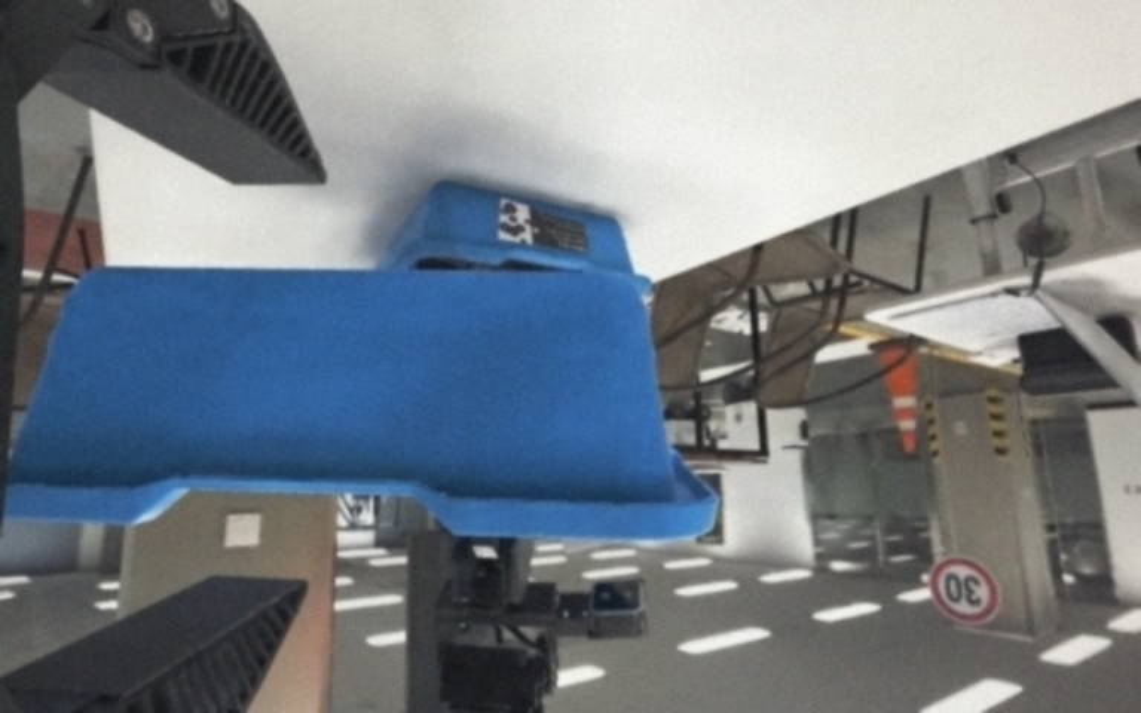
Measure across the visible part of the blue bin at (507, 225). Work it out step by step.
Real size: about 21.1 cm
Opposite edges: (402, 223), (626, 245)
Size in pixels = sqrt((626 - 402)^2 + (245 - 223)^2) = 225 px
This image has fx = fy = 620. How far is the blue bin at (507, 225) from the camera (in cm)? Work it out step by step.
Depth = focal length * real size / size in pixels = 620 * 21.1 / 225 = 58.1 cm
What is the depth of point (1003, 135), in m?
0.482
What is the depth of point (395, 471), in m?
0.178
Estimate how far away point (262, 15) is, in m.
0.348
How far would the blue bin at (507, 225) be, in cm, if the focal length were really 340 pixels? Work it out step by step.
Depth = focal length * real size / size in pixels = 340 * 21.1 / 225 = 31.9 cm
